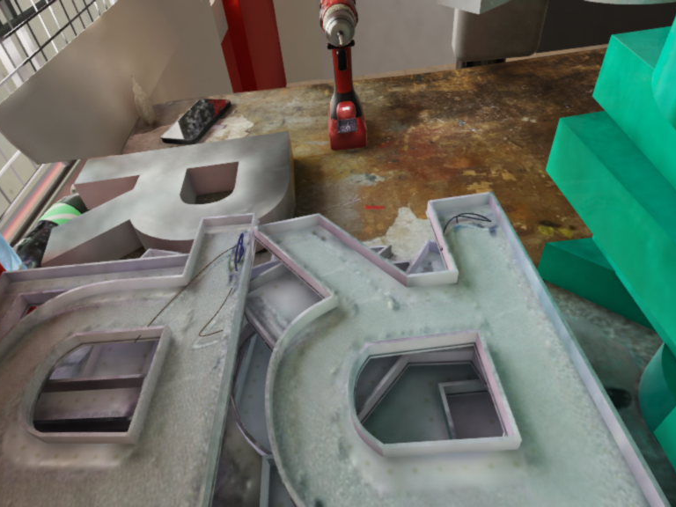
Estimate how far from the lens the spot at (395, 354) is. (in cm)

37.9

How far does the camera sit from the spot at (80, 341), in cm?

40.7

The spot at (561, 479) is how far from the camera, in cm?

30.5

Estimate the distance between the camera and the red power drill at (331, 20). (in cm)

61.0

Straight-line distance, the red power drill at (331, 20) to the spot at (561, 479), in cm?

56.8

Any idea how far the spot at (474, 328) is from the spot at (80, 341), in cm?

35.4

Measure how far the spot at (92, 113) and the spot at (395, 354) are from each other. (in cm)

73.1

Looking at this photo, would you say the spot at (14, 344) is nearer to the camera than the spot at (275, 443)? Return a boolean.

false

